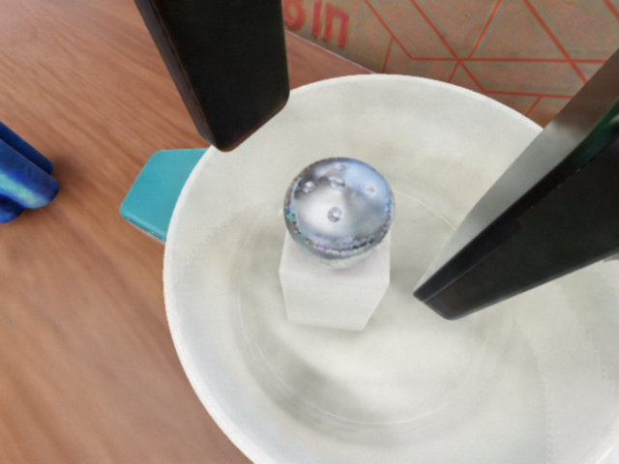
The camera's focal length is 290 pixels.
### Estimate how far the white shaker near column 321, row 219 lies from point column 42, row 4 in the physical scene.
approx. 349mm

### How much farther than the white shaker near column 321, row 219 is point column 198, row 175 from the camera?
approx. 29mm

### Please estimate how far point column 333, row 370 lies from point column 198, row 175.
approx. 88mm

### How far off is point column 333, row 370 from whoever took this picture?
approx. 116mm

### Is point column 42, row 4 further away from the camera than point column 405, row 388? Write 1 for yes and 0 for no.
1

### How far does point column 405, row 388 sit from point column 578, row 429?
approx. 56mm

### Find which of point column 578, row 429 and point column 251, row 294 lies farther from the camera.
point column 251, row 294

